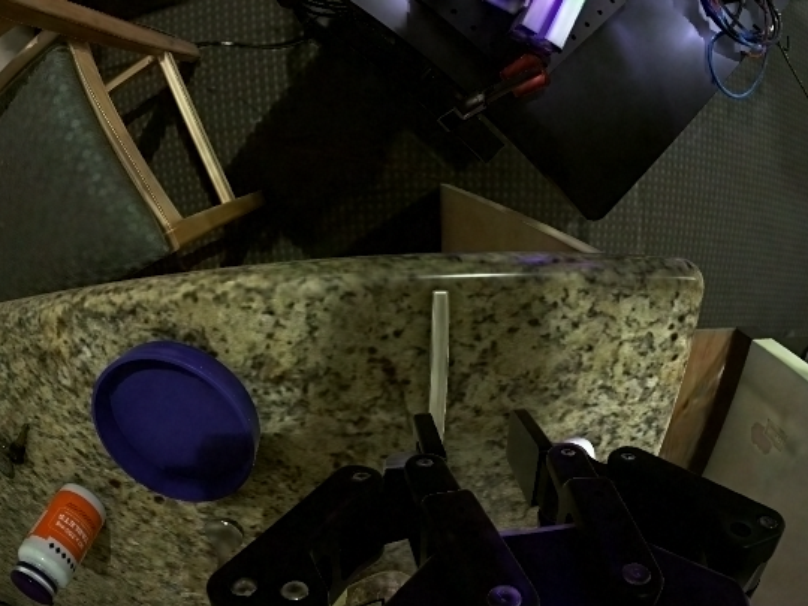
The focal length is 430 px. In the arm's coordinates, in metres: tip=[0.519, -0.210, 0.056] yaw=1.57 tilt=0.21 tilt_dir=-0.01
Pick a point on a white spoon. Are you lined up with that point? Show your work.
White spoon: at (440, 389)
Spot straight below the gripper: (439, 342)
Offset right in the image: about 0.002 m
Offset up in the image: about -0.031 m
Image right, in the arm's axes = (cos(yaw), sin(yaw)) = (cos(1.57), sin(1.57)) = (0.001, 1.000)
Image up, in the arm's axes = (-sin(yaw), cos(yaw)) = (-1.000, 0.001)
Move = offset right * image right + offset up * image up = 0.002 * (0.001, 1.000) + (-0.031) * (-1.000, 0.001) = (0.031, 0.002) m
Goal = tip + move = (0.519, -0.210) + (0.031, 0.002) = (0.550, -0.208) m
Length of the move = sqrt(0.031^2 + 0.002^2) = 0.031 m
Lined up (within 0.02 m)? 0.031 >= 0.02, so no
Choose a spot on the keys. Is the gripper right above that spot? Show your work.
Keys: at (5, 457)
Spot straight below the gripper: (439, 342)
Offset right in the image: about -0.385 m
Offset up in the image: about -0.101 m
Image right, in the arm's axes = (cos(yaw), sin(yaw)) = (cos(1.57), sin(1.57)) = (0.001, 1.000)
Image up, in the arm's axes = (-sin(yaw), cos(yaw)) = (-1.000, 0.001)
Move = offset right * image right + offset up * image up = -0.385 * (0.001, 1.000) + (-0.101) * (-1.000, 0.001) = (0.101, -0.385) m
Goal = tip + move = (0.519, -0.210) + (0.101, -0.385) = (0.620, -0.595) m
Length of the move = sqrt(0.101^2 + (-0.385)^2) = 0.398 m
Lined up (within 0.02 m)? 0.398 >= 0.02, so no
